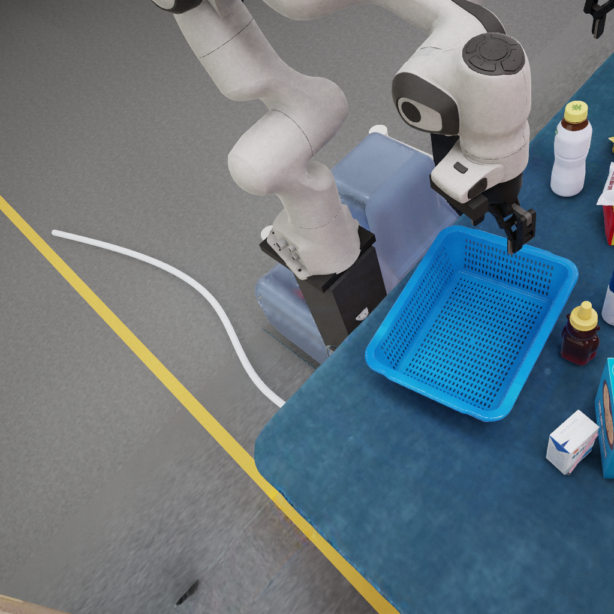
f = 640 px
[request] Find the distance between the white carton seen at (x=562, y=441) and the camera.
A. 985 mm B. 584 mm C. 346 mm
[reply] A
[request] Can you tell how far the blue basket seen at (x=456, y=241) is from the camera?
A. 1264 mm B. 1778 mm
[reply] A
[request] Okay, the spot at (x=385, y=176) versus the spot at (x=256, y=145): which one's closer to the camera?
A. the spot at (x=385, y=176) B. the spot at (x=256, y=145)
[reply] B
[request] Between the spot at (x=230, y=45) and the white bottle seen at (x=574, y=138), how much farther out is the latter?
A. 214 mm B. 27 mm C. 107 mm D. 54 mm
[reply] A
[request] Is the honey bottle seen at (x=586, y=347) nearer to the point the photo was taken from than the spot at (x=499, y=217)?
A. No B. Yes
[reply] A
[request] Let me know the depth of the spot at (x=575, y=346).
A. 1100 mm B. 1778 mm
[reply] A
[request] Work out how far the spot at (x=351, y=177) is from the camera's viewpoint.
A. 1529 mm B. 1019 mm
[reply] A
